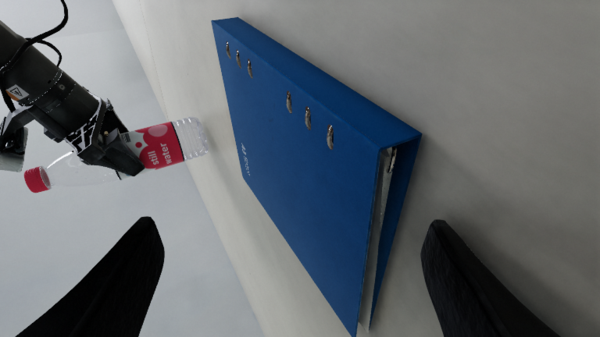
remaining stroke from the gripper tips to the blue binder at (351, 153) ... 0.026 m
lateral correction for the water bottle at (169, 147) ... left
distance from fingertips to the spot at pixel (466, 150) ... 0.068 m
